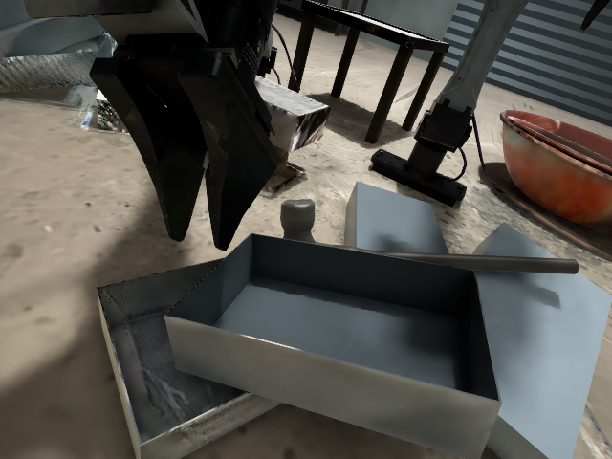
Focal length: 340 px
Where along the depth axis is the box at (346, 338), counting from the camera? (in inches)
10.9

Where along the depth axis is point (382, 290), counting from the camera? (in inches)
12.3

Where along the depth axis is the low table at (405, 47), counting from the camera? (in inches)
28.9

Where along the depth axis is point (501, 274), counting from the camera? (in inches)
13.5

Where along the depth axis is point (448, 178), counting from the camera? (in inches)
26.8

